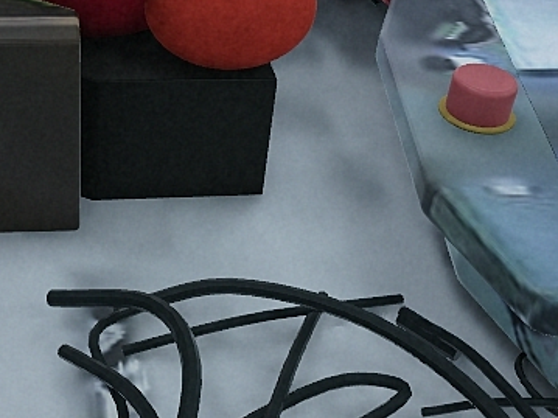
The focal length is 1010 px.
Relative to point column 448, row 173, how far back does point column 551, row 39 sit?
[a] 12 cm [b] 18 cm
[a]

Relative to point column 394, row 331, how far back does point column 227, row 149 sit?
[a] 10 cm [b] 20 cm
[a]

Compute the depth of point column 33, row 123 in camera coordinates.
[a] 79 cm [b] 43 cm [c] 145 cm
[b]

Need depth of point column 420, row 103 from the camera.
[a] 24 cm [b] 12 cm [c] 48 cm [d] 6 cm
[c]

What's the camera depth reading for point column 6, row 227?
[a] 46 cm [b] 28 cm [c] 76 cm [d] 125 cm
[a]

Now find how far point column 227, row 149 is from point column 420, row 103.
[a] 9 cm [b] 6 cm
[a]

